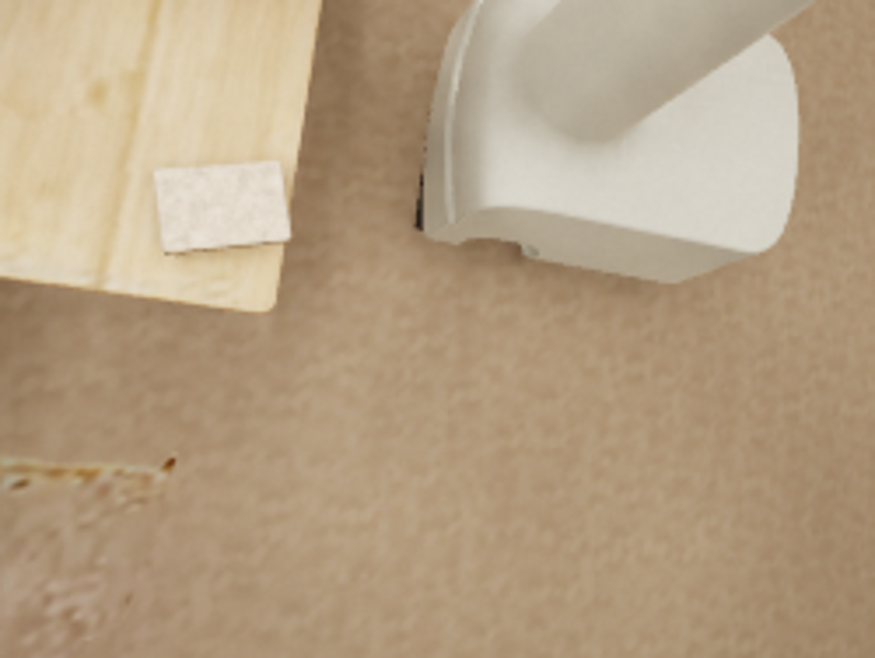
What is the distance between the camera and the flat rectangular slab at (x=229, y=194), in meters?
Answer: about 0.555 m
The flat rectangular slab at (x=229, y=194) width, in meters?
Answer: about 0.071 m
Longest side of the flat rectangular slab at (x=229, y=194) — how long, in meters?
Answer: about 0.105 m
